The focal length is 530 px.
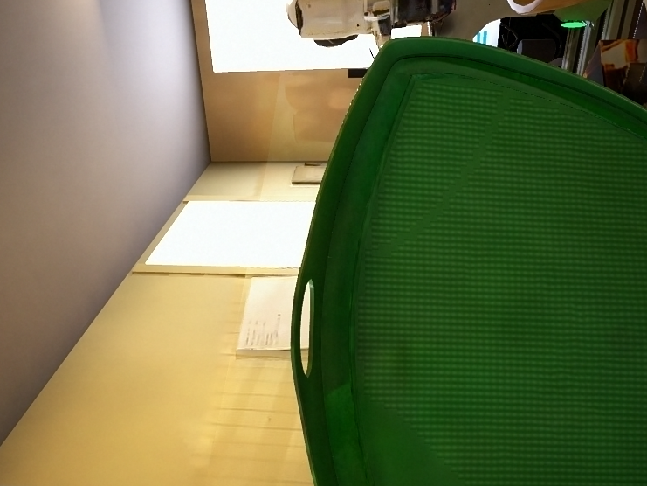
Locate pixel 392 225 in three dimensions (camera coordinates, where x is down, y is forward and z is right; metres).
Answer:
(-0.009, 0.262, 0.033)

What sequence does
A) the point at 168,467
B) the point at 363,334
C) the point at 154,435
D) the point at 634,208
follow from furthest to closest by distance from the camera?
the point at 154,435
the point at 168,467
the point at 634,208
the point at 363,334

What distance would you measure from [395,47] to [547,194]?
0.104 metres

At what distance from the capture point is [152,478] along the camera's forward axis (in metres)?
1.759

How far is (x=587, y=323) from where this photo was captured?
0.869ft

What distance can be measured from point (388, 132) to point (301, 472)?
173.3 cm

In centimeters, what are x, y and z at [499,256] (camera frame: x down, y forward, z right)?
(0.7, 26.9, 8.6)

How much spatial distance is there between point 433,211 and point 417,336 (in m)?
0.061

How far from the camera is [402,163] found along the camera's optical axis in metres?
0.264

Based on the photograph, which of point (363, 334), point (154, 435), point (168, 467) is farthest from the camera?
point (154, 435)

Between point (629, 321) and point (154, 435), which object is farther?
point (154, 435)

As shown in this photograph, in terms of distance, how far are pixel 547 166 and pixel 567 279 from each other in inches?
2.23

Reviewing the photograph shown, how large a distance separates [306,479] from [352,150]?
67.62 inches

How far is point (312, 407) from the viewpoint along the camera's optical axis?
8.81 inches

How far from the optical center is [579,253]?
27.1cm

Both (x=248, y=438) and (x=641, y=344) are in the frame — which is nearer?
(x=641, y=344)

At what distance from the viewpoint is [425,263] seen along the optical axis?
0.868 feet

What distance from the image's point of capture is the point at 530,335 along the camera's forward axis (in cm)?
26.5

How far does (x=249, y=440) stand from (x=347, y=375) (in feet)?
5.898

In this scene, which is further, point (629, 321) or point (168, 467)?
point (168, 467)

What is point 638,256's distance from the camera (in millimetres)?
272

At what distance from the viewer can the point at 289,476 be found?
1.769m

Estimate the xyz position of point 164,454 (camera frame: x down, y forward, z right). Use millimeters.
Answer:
(749, 1848, -564)
